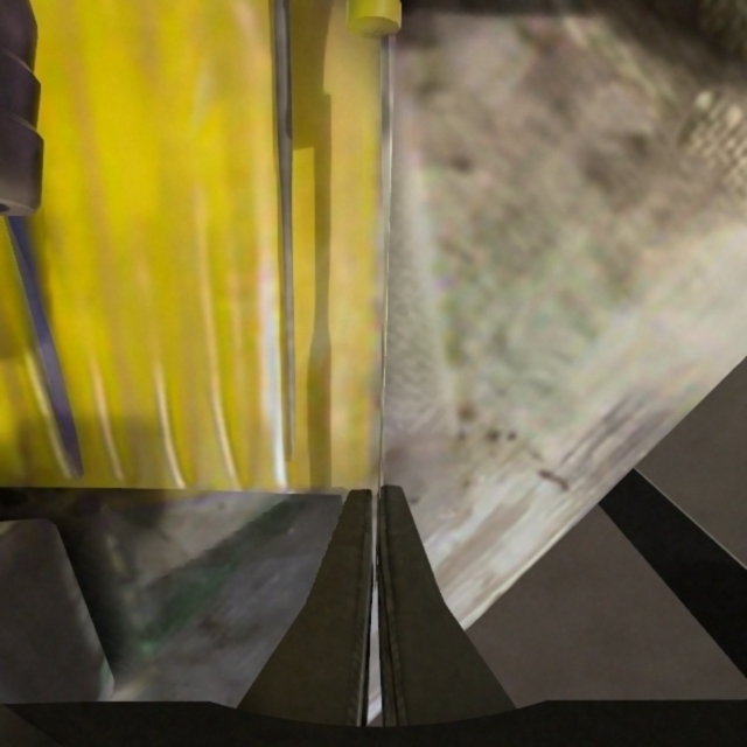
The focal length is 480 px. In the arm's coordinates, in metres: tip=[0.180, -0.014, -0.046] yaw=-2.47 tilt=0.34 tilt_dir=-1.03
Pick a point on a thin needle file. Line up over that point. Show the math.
Thin needle file: pixel (285, 132)
Where the gripper would land: (371, 464)
Gap right in the image ≈ -0.016 m
Gap up in the image ≈ 0.076 m
Image right, in the arm's axes = (cos(yaw), sin(yaw)) = (cos(-2.47), sin(-2.47)) = (-0.783, -0.622)
Image up, in the arm's axes = (-sin(yaw), cos(yaw)) = (0.622, -0.783)
Move = gap right × image right + gap up × image up = -0.016 × (-0.783, -0.622) + 0.076 × (0.622, -0.783) = (0.060, -0.050) m
New position = tip + move = (0.180, -0.014) + (0.060, -0.050) = (0.240, -0.064) m
Length of the move = √(0.060² + (-0.050)²) = 0.078 m
Lined up before moving (within 0.02 m)? 0.078 ≥ 0.02, so no
